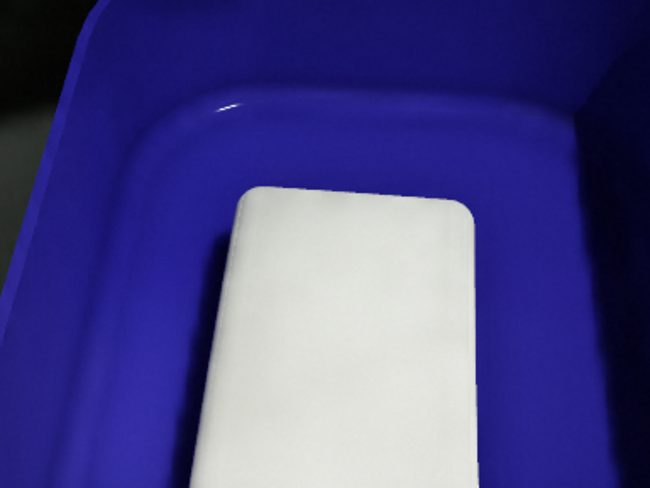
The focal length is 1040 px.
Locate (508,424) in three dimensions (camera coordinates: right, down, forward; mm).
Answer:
(20, 19, 111)

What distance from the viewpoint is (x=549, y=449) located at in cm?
10.9

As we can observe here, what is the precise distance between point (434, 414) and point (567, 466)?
22mm

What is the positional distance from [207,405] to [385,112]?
0.057 m

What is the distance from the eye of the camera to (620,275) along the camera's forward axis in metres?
0.123

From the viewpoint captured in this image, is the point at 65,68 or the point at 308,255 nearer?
the point at 308,255

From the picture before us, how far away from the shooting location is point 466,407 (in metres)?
0.095

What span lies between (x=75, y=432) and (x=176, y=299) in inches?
0.80

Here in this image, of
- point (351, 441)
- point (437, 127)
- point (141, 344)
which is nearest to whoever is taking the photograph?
point (351, 441)

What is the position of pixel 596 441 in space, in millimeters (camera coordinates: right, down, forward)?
(29, 21, 110)

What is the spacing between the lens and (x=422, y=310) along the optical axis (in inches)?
3.96

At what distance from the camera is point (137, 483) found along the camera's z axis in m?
0.105

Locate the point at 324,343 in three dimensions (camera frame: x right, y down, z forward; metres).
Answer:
(0.000, 0.009, 0.098)

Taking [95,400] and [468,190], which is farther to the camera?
[468,190]

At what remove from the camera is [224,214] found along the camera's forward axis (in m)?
0.127

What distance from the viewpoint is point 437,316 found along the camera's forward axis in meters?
0.100

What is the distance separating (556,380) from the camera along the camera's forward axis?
0.374 feet

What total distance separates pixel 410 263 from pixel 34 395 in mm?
38

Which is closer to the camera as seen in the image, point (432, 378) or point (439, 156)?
point (432, 378)

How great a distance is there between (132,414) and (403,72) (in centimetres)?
5.7

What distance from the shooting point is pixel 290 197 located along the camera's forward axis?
109 mm

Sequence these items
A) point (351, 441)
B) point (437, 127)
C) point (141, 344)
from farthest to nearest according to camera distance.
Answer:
point (437, 127), point (141, 344), point (351, 441)
